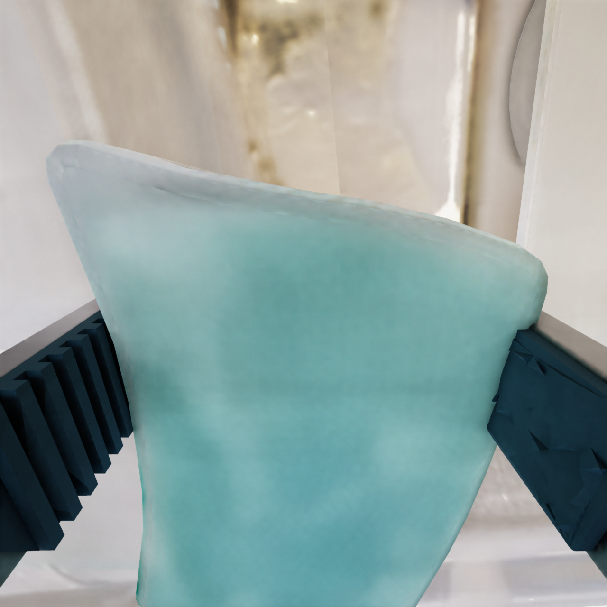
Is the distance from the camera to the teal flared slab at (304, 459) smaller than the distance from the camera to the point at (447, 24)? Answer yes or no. yes
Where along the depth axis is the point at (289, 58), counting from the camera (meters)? 0.184m
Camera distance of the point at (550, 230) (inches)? 6.2in
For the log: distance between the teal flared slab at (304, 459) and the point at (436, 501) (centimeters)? 3.1cm
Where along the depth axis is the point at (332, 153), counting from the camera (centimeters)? 20.2cm
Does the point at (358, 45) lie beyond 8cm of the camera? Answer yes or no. yes
